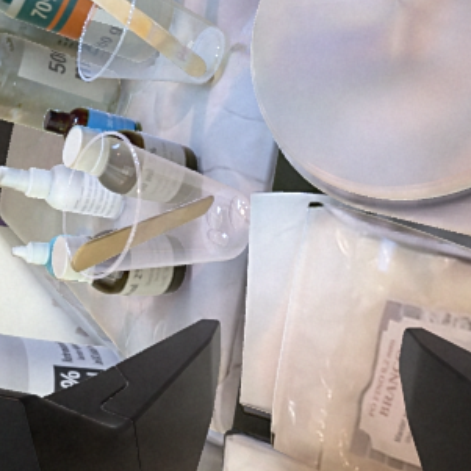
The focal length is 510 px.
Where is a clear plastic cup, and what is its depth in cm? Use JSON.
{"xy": [144, 190], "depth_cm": 21.7}
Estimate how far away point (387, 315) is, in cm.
18.6
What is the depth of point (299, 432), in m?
0.214
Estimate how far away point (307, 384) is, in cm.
21.2
